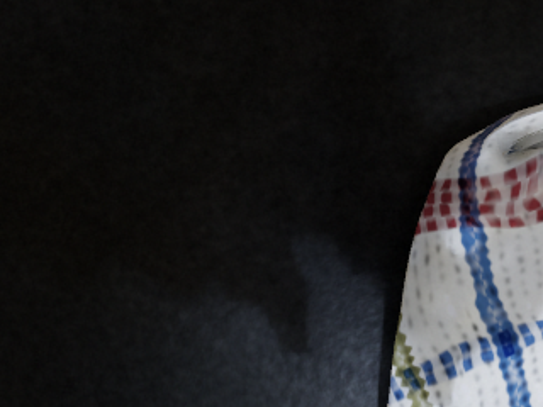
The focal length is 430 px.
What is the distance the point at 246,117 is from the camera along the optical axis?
0.487 feet

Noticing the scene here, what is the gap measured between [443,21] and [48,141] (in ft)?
0.440

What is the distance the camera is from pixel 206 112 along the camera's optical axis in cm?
15.2

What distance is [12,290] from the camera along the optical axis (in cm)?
16.2

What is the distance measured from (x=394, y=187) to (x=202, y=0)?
0.285ft

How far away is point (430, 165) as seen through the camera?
0.131 meters

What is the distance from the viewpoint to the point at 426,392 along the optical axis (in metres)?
0.105

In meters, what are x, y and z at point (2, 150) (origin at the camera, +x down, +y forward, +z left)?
(-0.015, 0.169, 0.083)

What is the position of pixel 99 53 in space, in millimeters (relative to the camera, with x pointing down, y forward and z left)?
(-47, 164, 51)

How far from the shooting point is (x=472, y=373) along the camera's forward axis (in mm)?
101

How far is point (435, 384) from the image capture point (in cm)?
10.4

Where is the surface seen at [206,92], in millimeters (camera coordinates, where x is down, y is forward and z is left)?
(-35, 153, 18)

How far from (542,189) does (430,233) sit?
0.100 feet

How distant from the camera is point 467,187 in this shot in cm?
10.1

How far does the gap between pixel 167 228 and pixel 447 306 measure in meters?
0.093

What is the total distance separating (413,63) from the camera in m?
0.136

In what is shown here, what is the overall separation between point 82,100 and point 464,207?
0.419 ft

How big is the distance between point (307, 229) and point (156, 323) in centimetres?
5.8
